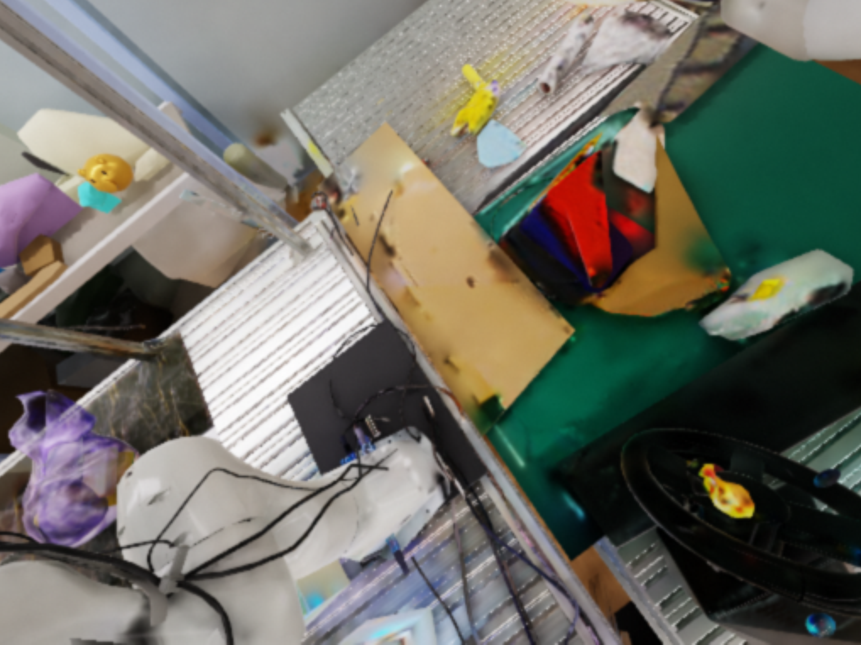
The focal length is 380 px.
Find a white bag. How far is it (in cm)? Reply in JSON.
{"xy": [826, 273], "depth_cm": 62.1}
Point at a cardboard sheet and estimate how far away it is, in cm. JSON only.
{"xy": [438, 254], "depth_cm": 85.3}
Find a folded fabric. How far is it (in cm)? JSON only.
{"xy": [528, 253], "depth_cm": 80.4}
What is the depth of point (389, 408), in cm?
72.1
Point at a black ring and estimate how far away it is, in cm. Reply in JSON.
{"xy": [794, 584], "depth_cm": 34.1}
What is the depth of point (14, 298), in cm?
134.3
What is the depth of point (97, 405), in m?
0.942
